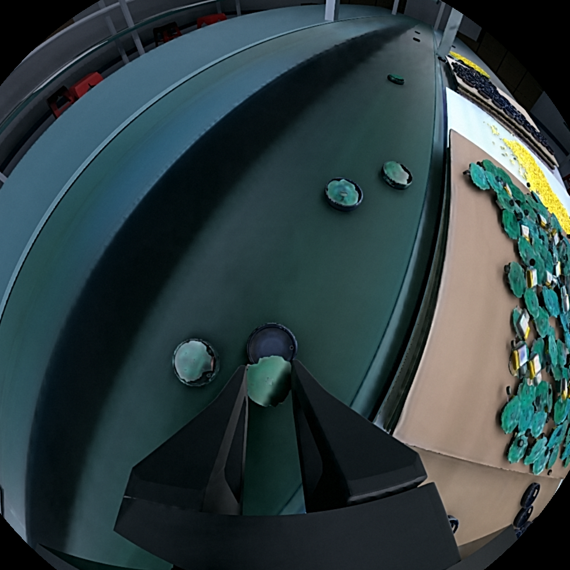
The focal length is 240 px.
the green circuit board seen at (513, 277) fingertip range: 0.18m
